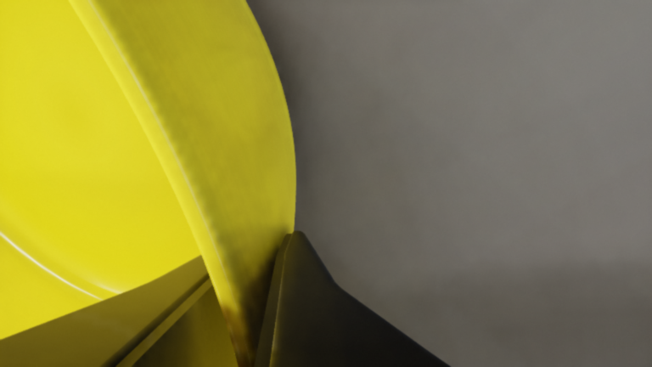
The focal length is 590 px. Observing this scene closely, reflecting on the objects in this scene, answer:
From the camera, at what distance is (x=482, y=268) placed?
15.7 centimetres

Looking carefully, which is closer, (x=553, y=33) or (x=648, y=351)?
(x=553, y=33)

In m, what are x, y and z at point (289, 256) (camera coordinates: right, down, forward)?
(-0.005, 0.009, 0.073)

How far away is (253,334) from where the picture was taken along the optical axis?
0.193 ft

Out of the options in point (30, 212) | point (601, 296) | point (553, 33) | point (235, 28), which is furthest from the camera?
point (30, 212)

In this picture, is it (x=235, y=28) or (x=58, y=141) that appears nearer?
(x=235, y=28)

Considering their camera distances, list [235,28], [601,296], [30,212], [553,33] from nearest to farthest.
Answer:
[235,28], [553,33], [601,296], [30,212]

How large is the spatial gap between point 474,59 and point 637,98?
0.036 m

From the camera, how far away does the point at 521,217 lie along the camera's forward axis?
5.82 inches

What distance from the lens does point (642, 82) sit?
0.415 ft

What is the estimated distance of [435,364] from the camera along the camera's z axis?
0.120 ft

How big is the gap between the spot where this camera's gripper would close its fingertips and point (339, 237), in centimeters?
6.7

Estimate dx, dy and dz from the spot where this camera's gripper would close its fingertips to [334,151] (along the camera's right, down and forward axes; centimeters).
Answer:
(1.1, -2.0, 5.4)

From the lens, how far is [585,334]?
158 mm

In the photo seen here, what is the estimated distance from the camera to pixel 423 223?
156 mm

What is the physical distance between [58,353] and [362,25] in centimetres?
11.2

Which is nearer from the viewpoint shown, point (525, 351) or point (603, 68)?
point (603, 68)

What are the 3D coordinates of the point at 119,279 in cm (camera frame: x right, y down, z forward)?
(-5.9, 2.7, 16.8)

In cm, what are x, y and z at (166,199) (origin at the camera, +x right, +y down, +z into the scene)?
(-3.9, 0.4, 14.5)

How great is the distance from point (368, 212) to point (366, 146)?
0.063ft

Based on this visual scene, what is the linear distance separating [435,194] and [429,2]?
0.157 feet

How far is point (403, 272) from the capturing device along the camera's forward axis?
0.165 m

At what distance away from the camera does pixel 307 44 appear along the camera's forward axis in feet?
0.468

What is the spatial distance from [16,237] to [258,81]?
12.7 centimetres

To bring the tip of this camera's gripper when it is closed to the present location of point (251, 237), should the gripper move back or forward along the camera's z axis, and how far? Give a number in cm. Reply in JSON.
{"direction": "back", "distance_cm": 3.2}

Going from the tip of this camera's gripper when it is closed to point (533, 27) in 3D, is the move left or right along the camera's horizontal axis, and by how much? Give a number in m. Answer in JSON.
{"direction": "right", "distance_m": 0.053}

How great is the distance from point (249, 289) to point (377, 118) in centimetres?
9.1
